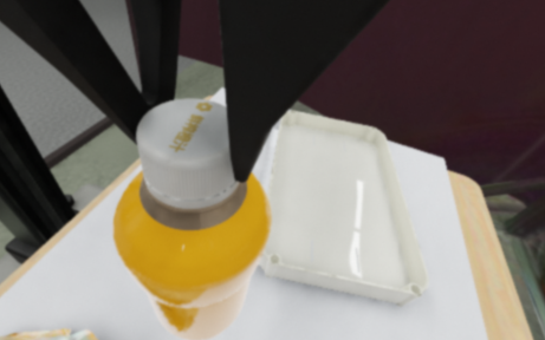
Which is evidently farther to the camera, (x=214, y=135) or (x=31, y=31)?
(x=214, y=135)

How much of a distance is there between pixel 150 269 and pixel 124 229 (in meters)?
0.02

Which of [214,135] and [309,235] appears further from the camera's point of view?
[309,235]

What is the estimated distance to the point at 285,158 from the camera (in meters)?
0.47

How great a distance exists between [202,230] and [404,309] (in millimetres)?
338

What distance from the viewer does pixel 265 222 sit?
10.0cm

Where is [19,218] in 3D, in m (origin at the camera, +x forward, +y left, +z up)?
(0.553, 0.547, -0.102)

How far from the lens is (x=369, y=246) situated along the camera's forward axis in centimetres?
37.4

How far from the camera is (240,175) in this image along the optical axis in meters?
0.07

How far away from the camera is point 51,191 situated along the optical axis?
1.967 ft

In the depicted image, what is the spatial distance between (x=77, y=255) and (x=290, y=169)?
1.017ft

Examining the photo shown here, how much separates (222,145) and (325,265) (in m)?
0.31

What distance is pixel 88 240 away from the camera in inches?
12.47

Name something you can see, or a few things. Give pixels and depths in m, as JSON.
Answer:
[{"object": "cream plastic tray", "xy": [305, 178], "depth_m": 0.441}, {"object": "orange juice bottle", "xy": [150, 235], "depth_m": 0.082}]

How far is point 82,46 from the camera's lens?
50 mm

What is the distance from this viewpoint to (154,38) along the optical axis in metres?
0.07

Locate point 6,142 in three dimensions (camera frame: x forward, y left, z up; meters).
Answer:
(0.458, 0.484, 0.053)

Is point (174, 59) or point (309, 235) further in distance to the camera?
point (309, 235)
